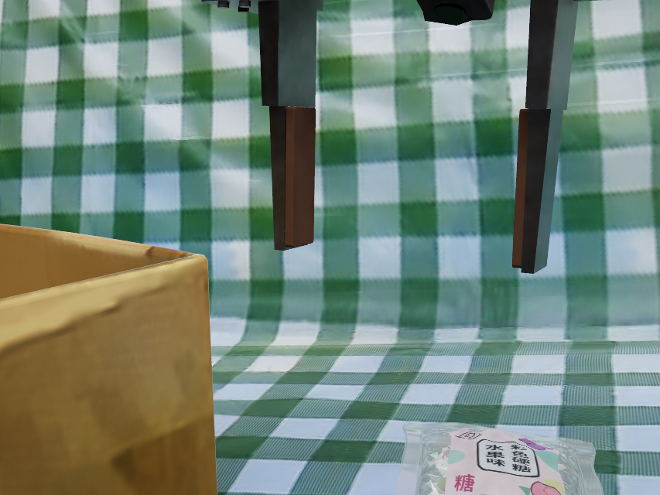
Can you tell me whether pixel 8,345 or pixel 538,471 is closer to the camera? Pixel 8,345
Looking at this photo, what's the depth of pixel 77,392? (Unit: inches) 12 inches
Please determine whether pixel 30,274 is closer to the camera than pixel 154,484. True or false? False
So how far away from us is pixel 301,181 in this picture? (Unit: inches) 12 inches
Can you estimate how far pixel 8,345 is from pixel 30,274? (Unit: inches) 6 inches
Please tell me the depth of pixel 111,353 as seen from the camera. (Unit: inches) 12 inches
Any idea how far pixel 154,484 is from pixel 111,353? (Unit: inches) 2 inches
